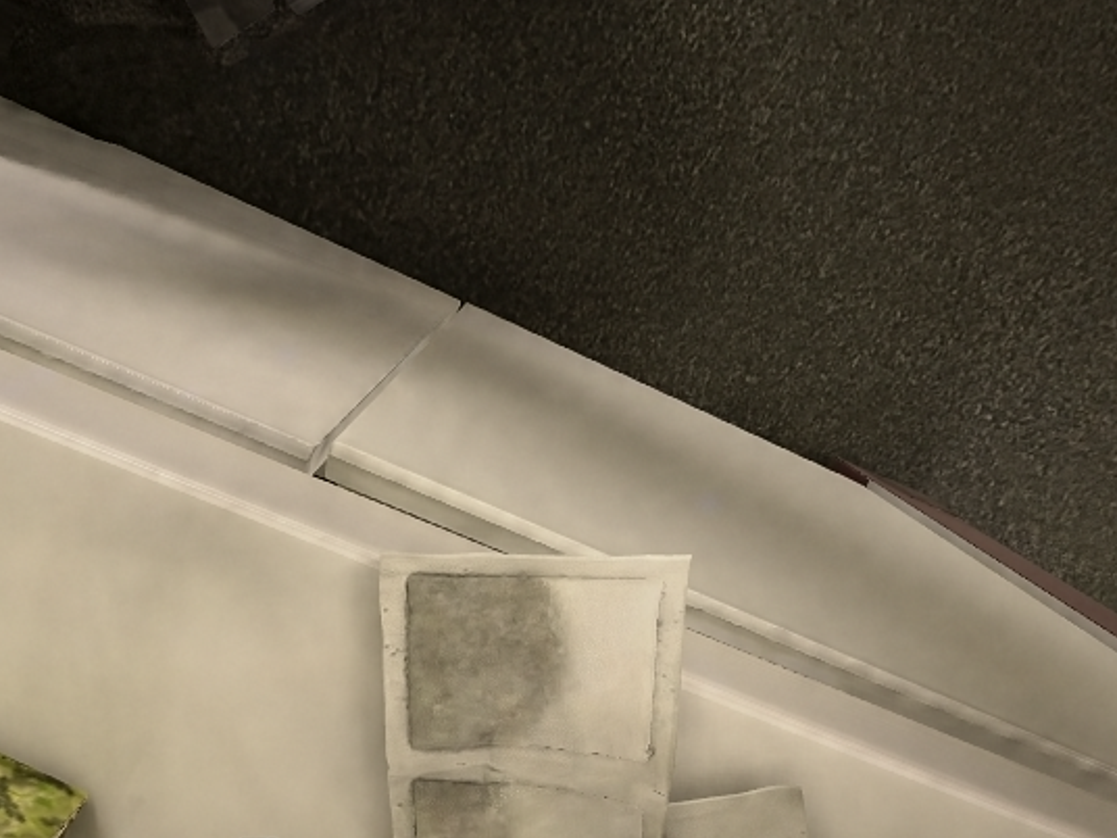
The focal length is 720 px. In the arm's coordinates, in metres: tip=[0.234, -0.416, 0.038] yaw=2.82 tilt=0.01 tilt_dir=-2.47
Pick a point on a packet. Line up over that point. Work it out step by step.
Packet: pixel (590, 643)
Going straight down, the gripper lands at: (510, 689)
Gap right in the image ≈ 0.020 m
Gap up in the image ≈ 0.012 m
Image right, in the arm's axes = (cos(yaw), sin(yaw)) = (cos(2.82), sin(2.82)) = (-0.949, 0.316)
Image up, in the arm's axes = (-sin(yaw), cos(yaw)) = (-0.316, -0.949)
Move = gap right * image right + gap up * image up = 0.020 * (-0.949, 0.316) + 0.012 * (-0.316, -0.949) = (-0.023, -0.005) m
New position = tip + move = (0.234, -0.416) + (-0.023, -0.005) = (0.211, -0.421) m
Length of the move = sqrt((-0.023)^2 + (-0.005)^2) = 0.024 m
Lined up to begin with (within 0.02 m)? 0.024 >= 0.02, so no
